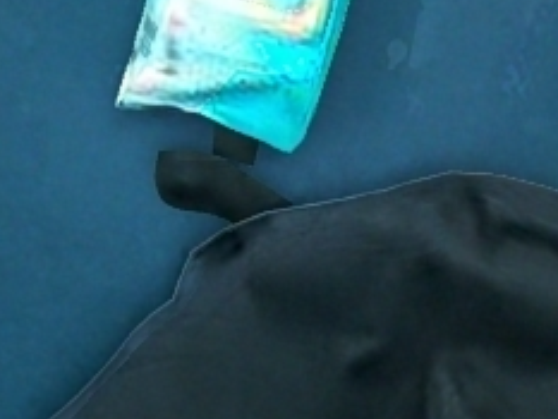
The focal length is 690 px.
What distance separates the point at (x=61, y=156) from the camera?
0.351 metres
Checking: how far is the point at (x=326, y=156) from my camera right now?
0.360 metres
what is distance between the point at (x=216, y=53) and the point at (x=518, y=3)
0.172 metres
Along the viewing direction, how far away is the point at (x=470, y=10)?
0.361 metres
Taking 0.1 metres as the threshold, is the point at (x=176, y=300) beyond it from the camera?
yep
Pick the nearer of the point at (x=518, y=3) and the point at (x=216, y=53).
the point at (x=216, y=53)
